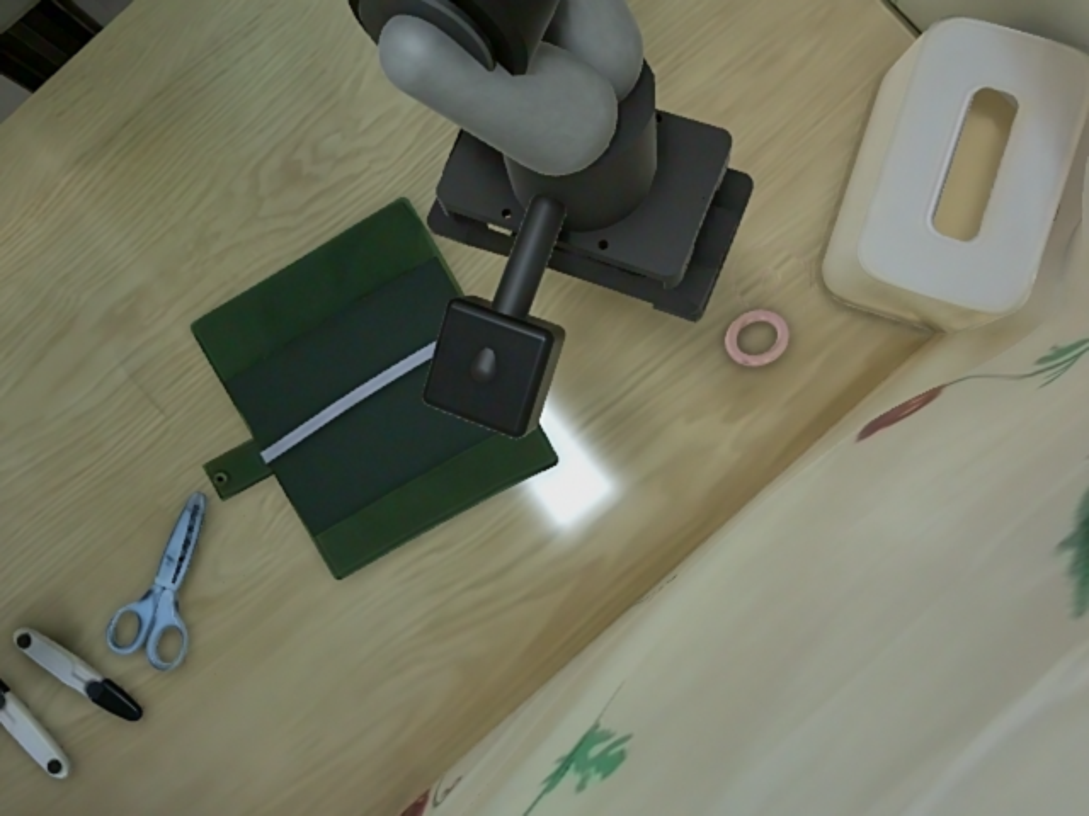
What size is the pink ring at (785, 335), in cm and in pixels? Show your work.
True size ≈ 4.6 cm
Edge pixels: (724, 337), (789, 337)
Apparent size = 789 - 724 = 65 px
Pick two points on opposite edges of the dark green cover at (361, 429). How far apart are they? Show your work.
True size ≈ 22.5 cm
Edge pixels: (272, 275), (422, 533)
Apparent size = sqrt((422 - 272)^2 + (533 - 275)^2) = 298 px
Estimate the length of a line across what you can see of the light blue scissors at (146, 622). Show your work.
True size ≈ 5.6 cm
Edge pixels: (118, 612), (186, 637)
Apparent size = sqrt((186 - 118)^2 + (637 - 612)^2) = 72 px
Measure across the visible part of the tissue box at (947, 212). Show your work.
True size ≈ 19.6 cm
Edge pixels: (912, 324), (1006, 27)
Apparent size = sqrt((1006 - 912)^2 + (324 - 27)^2) = 312 px
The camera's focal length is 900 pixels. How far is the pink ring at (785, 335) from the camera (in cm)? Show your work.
Depth = focal length * true size / apparent size = 900 * 4.6 / 65 = 63.7 cm
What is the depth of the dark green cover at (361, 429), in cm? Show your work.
Depth = focal length * true size / apparent size = 900 * 22.5 / 298 = 68.0 cm
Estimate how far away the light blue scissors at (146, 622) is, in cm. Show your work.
Depth = focal length * true size / apparent size = 900 * 5.6 / 72 = 70.0 cm
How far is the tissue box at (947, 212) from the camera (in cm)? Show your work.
Depth = focal length * true size / apparent size = 900 * 19.6 / 312 = 56.5 cm
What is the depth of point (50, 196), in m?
0.699
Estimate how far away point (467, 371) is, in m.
0.323
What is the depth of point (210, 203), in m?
0.691
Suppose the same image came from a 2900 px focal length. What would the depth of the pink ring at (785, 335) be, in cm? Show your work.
Depth = focal length * true size / apparent size = 2900 * 4.6 / 65 = 205.2 cm
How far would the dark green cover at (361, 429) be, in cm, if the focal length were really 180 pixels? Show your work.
Depth = focal length * true size / apparent size = 180 * 22.5 / 298 = 13.6 cm
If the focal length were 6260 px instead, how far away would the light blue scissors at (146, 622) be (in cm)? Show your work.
Depth = focal length * true size / apparent size = 6260 * 5.6 / 72 = 486.9 cm
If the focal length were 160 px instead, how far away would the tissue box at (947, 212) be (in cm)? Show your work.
Depth = focal length * true size / apparent size = 160 * 19.6 / 312 = 10.1 cm
